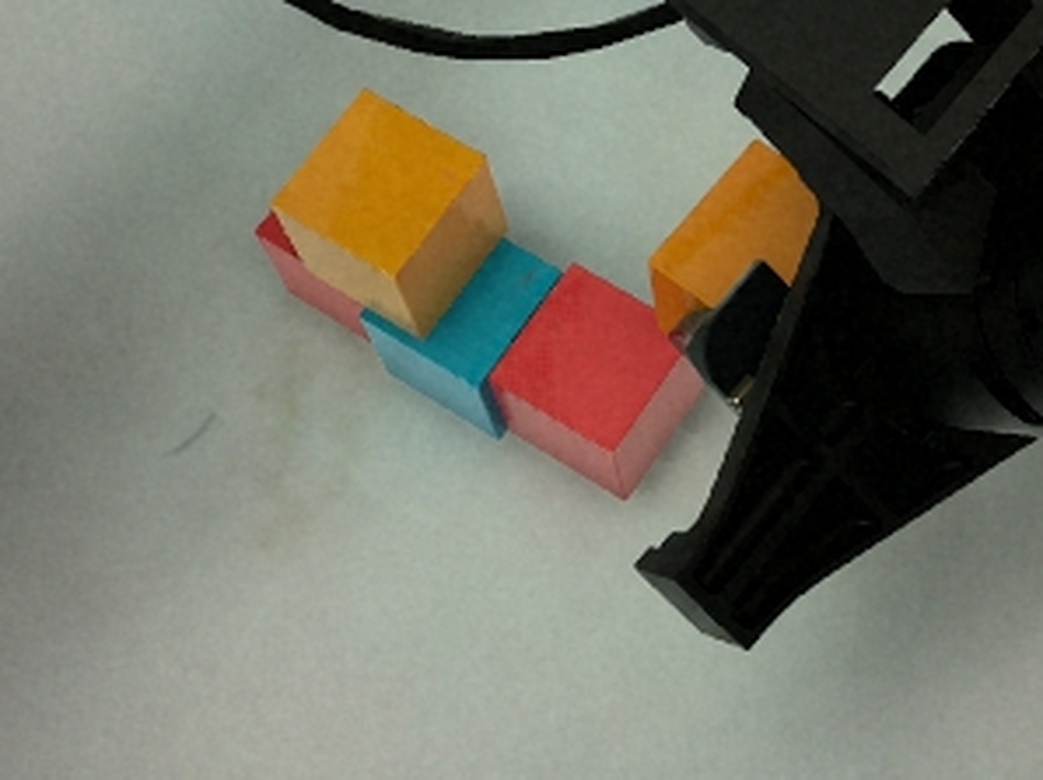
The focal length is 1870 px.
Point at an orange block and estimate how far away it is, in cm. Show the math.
Location: (397, 225)
Edge pixels: (313, 150), (475, 272)
Size in the image = sqrt((475 - 313)^2 + (272 - 150)^2) = 203 px
Physical size: about 5.4 cm
Depth = focal length * physical size / size in the image = 1870 * 5.4 / 203 = 49.7 cm
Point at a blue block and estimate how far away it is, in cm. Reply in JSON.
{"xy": [449, 355], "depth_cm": 48.7}
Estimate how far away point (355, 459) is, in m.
0.52
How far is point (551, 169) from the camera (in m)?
0.55
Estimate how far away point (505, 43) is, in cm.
35.7
